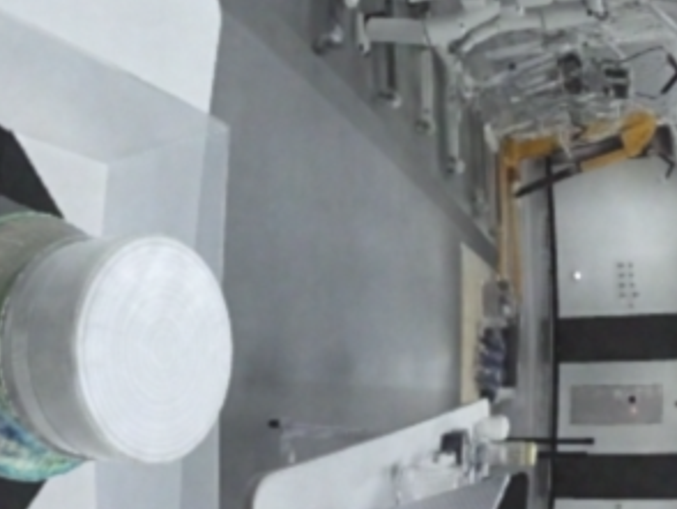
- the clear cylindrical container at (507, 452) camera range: 1.52 meters
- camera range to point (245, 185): 1.84 meters
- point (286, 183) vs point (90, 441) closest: point (90, 441)
